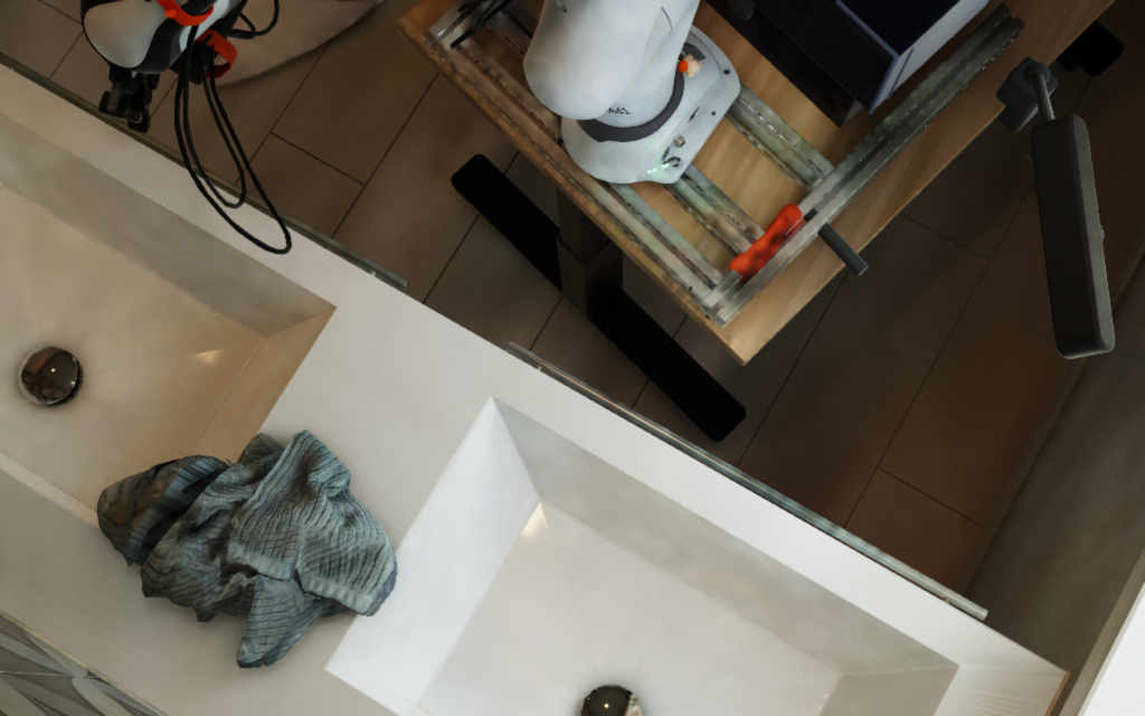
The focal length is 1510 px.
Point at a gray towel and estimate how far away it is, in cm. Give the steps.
Position in the image: (246, 523)
Edges: (145, 597), (353, 496)
Size in the image = √((353 − 145)² + (597 − 496)²) = 231 px
Real size ≈ 22.6 cm
Distance = focal length × real size ÷ size in the image = 1510 × 22.6 ÷ 231 = 147.7 cm
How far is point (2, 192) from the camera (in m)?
1.805
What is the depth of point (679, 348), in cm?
240.0
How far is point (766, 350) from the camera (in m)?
2.515
